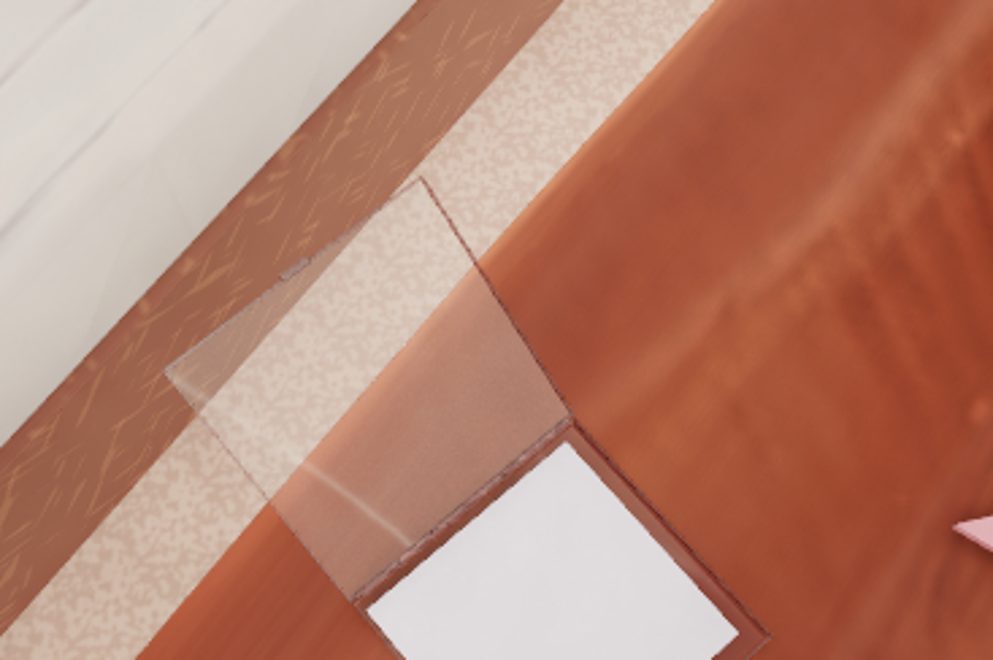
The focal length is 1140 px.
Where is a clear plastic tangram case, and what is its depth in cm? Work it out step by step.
Location: (510, 599)
Opposite edges: (355, 608), (581, 424)
Span in the image = √((581 − 355)² + (608 − 424)²) = 291 px
True span ≈ 11.6 cm
Depth = focal length × true span ÷ span in the image = 1140 × 11.6 ÷ 291 = 45.4 cm
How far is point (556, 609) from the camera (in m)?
0.44
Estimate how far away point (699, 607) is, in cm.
44.1
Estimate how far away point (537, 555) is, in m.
0.44
